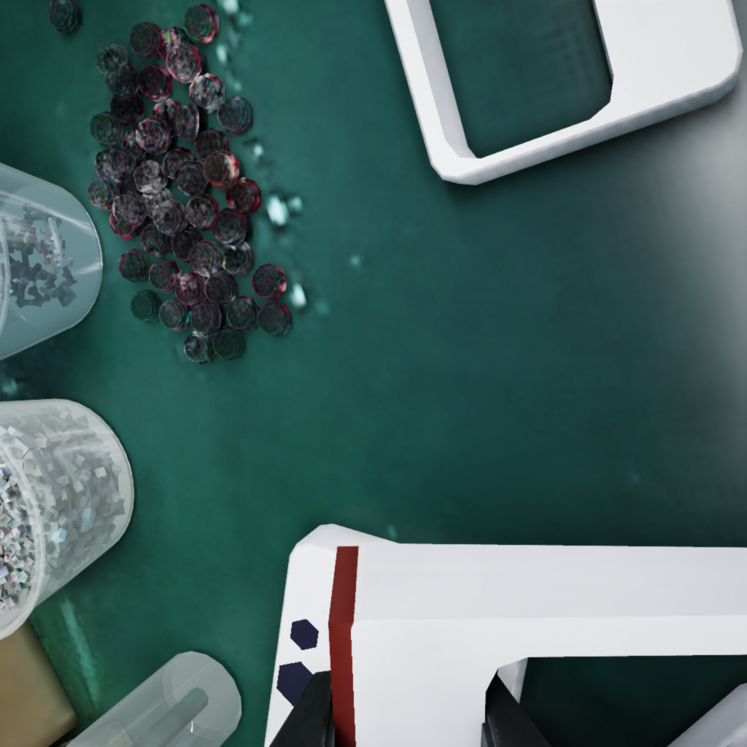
Relative to the jaws, the side-to-side position of the small round disc at (157,76) is 6.5 cm left.
Projected onto the approach axis, the distance from the fingertips to the small round disc at (157,76) comes to 15.3 cm.
